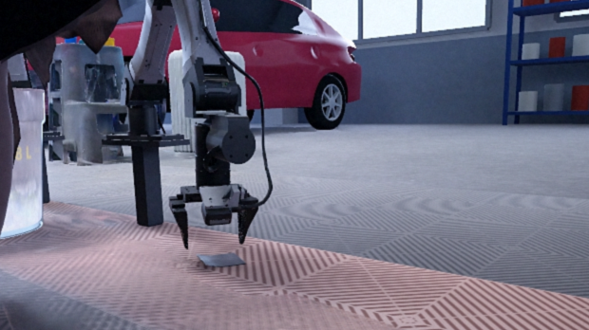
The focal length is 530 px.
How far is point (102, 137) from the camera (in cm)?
262.6
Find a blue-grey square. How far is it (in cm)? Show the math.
Position in the image: (223, 263)
Endpoints: (202, 261), (242, 259)
Apparent size = √((242 − 202)² + (261 − 259)²) = 40 px
True size ≈ 6.8 cm
Depth = focal length × true size / apparent size = 530 × 6.8 / 40 = 90.1 cm
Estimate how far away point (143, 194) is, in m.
1.175
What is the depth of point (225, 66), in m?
0.849
